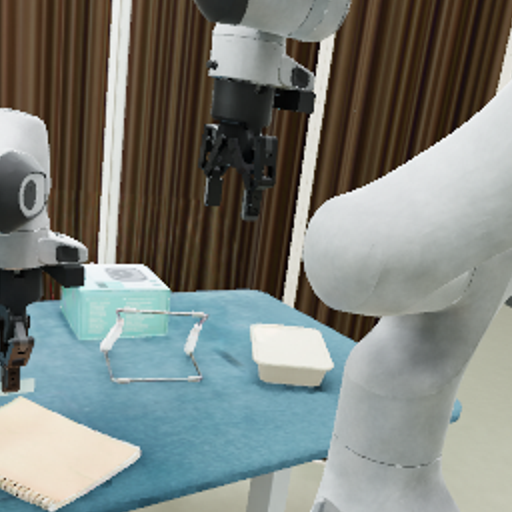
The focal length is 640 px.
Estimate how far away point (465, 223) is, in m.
0.48
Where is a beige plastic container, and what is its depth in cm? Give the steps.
Location: (277, 373)
Edges: (260, 372), (321, 379)
Apparent size = √((321 − 260)² + (379 − 372)²) = 61 px
Real size ≈ 10.8 cm
Distance from the camera = focal length × real size / apparent size = 640 × 10.8 / 61 = 113.3 cm
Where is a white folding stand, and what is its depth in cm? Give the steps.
Location: (193, 379)
Edges: (102, 344), (193, 349)
Apparent size = √((193 − 102)² + (349 − 344)²) = 91 px
Real size ≈ 16.1 cm
Distance from the camera = focal length × real size / apparent size = 640 × 16.1 / 91 = 113.2 cm
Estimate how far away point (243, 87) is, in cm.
75.4
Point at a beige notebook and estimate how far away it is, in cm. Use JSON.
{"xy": [41, 449], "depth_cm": 80.5}
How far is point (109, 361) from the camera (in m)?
1.09
